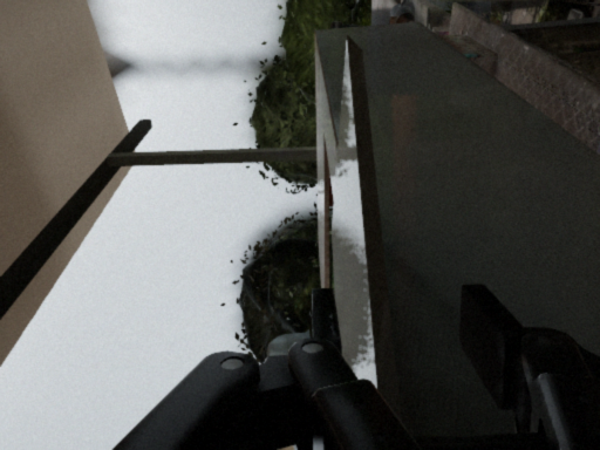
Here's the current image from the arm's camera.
**Report the depth value at pixel column 502, row 104. Answer in a sentence.**
The camera is 20.8 in from pixel column 502, row 104.

**Camera distance of pixel column 428, row 39? Answer in a sentence.**
The depth is 33.3 in.

**nearer the camera? pixel column 143, row 422 or pixel column 365, row 295
Tell me briefly.**
Pixel column 143, row 422, by the look of it.

**Pixel column 511, row 404 and pixel column 369, row 149: which is further from the camera? Answer in a sentence.**
That's pixel column 369, row 149.

**what depth is pixel column 281, row 347 at
Tell me briefly.**
5.2 in or so.

**From pixel column 428, row 39, how far is pixel column 143, row 422? Tell me briefly.**
Estimated: 33.9 in.

**how far pixel column 511, row 404 from pixel column 281, row 347
Tell me briefly.**
Best guess: 2.4 in.

**What is the true 3D distance from pixel column 365, row 295 to pixel column 502, row 104? Answer in a sentence.**
It comes to 16.0 in.

